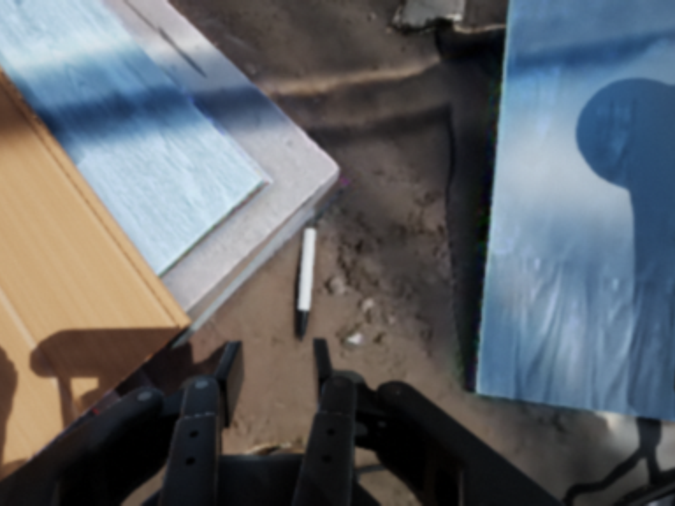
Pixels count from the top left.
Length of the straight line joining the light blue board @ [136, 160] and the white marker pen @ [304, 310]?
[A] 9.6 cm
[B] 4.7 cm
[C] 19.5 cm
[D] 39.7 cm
[C]

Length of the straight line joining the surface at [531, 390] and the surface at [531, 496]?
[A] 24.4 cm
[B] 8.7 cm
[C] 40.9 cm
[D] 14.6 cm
[A]

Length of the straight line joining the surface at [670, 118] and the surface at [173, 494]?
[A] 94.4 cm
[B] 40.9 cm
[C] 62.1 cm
[B]

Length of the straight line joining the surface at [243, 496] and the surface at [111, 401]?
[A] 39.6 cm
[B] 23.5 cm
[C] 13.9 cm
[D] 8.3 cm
[B]

